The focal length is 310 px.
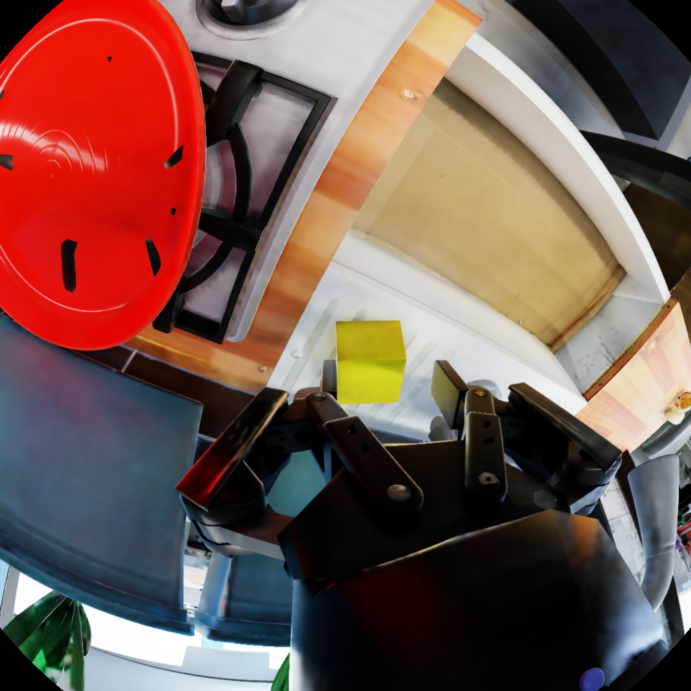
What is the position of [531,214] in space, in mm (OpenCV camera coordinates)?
(168, -119, 225)

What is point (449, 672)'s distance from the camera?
0.019 meters

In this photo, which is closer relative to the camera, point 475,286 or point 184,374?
point 184,374

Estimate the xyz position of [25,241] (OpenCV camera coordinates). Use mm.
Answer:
(-179, -58, 97)

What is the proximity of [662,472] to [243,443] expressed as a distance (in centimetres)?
21.7

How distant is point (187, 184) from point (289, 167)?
0.041m

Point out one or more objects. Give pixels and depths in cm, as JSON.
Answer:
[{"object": "gray faucet", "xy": [651, 484], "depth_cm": 10.0}, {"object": "yellow block", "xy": [371, 347], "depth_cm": 17.8}]

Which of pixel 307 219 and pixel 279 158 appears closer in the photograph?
pixel 279 158

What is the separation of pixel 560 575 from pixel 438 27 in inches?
7.41

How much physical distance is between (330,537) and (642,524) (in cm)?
18.9

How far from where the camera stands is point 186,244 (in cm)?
9.9

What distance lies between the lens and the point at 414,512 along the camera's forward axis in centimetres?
6.4

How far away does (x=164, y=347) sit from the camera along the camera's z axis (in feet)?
0.636

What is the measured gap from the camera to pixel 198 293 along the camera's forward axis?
6.03 inches

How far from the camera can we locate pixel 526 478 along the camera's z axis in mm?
76

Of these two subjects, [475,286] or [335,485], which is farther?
[475,286]

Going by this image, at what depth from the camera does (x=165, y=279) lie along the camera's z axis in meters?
0.116

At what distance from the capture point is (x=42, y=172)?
0.252 ft
